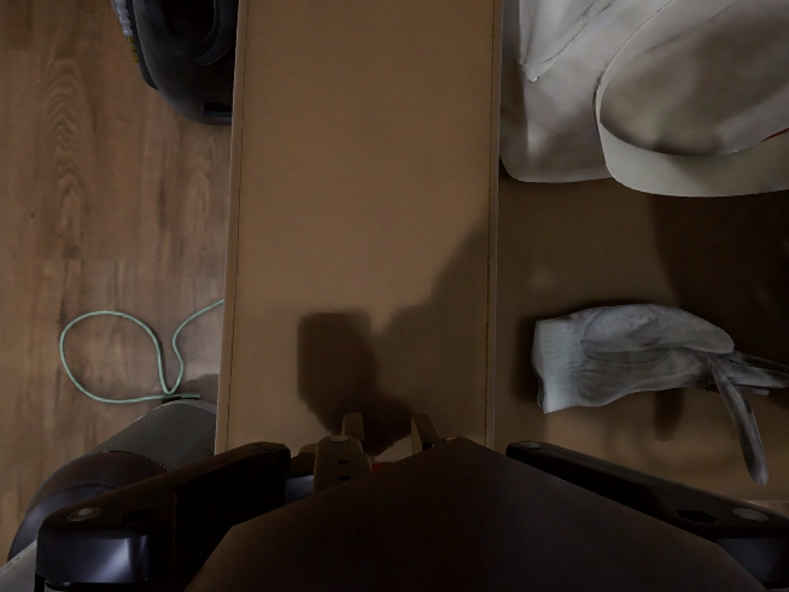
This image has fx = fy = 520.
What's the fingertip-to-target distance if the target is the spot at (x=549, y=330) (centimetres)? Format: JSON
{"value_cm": 25.8}
